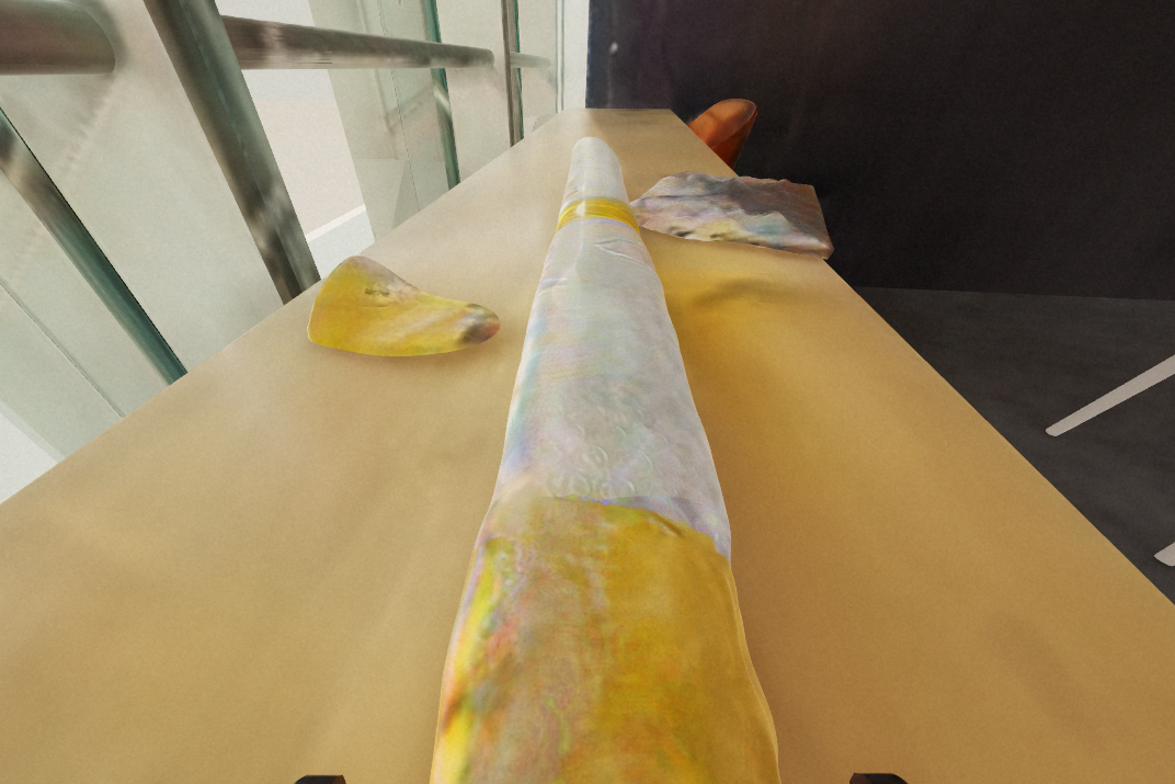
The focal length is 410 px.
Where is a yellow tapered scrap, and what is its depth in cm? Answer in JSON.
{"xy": [433, 325], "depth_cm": 26.3}
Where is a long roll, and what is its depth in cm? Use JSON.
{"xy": [614, 547], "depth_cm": 9.2}
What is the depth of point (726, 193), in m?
0.494
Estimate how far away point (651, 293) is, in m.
0.198
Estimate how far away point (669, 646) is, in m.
0.075
